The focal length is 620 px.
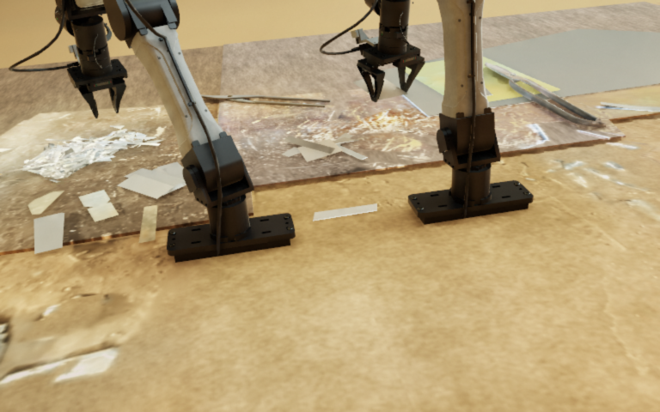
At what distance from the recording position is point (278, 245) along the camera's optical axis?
3.204 feet

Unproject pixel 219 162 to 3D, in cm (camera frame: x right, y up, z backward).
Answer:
(-16.5, 6.5, -92.4)

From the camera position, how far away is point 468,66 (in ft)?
3.098

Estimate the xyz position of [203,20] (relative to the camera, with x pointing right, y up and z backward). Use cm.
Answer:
(-55.1, 80.9, -269.3)

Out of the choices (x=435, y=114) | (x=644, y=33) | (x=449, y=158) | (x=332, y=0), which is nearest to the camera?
(x=449, y=158)

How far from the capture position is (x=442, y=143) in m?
0.994

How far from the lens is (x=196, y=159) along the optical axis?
2.997 ft

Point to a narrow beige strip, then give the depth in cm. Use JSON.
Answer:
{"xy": [147, 225], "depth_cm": 105.2}

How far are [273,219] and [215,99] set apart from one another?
0.715 m

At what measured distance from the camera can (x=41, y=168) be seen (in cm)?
129.9

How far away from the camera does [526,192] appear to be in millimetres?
1034

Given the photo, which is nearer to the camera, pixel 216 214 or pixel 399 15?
pixel 216 214

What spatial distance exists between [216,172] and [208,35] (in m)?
1.638

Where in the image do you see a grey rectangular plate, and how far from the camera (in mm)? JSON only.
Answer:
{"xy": [52, 240], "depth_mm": 1025}

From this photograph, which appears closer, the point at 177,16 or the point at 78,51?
the point at 177,16

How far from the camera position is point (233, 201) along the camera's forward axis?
0.943m

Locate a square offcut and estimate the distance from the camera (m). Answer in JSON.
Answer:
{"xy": [306, 154], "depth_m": 1.270}

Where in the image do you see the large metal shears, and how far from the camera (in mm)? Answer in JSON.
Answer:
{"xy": [590, 118], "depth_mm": 1327}

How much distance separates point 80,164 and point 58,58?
3.674 ft

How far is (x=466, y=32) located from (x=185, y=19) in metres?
2.074

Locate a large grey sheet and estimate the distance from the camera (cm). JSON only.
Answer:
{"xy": [634, 57], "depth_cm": 174.9}

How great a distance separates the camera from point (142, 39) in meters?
0.923
